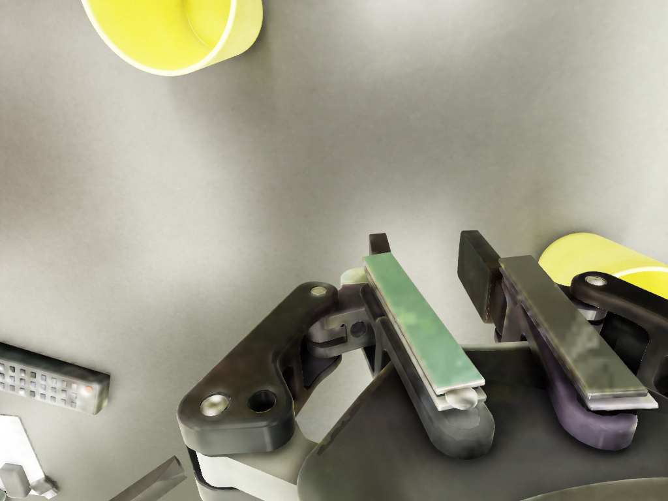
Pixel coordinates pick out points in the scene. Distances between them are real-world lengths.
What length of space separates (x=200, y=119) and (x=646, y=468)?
302 millimetres

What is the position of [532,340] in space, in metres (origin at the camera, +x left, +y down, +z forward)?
(-0.046, 0.021, 0.093)

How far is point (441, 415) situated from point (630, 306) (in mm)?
70

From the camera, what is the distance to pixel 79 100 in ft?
0.976

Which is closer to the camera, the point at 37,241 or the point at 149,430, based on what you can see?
the point at 37,241

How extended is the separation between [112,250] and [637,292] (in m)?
0.363

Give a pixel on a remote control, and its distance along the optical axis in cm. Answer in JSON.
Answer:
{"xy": [92, 393], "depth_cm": 39.4}

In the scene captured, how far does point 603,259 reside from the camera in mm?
237

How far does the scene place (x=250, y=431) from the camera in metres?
0.077

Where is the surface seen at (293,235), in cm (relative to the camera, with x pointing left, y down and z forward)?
(3.3, -1.2, 32.2)

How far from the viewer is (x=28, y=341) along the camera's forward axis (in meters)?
0.401

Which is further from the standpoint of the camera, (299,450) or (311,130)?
(311,130)

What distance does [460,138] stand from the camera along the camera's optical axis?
0.278m

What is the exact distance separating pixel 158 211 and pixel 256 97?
12.5 centimetres

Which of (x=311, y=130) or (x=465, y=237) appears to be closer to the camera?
(x=465, y=237)

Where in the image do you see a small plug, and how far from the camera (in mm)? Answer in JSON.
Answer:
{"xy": [44, 486], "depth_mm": 482}

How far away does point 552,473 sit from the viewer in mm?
67

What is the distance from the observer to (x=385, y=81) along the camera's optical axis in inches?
10.59

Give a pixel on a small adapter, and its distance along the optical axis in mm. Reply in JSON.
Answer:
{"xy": [8, 472], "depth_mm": 468}

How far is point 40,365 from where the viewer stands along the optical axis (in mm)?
390
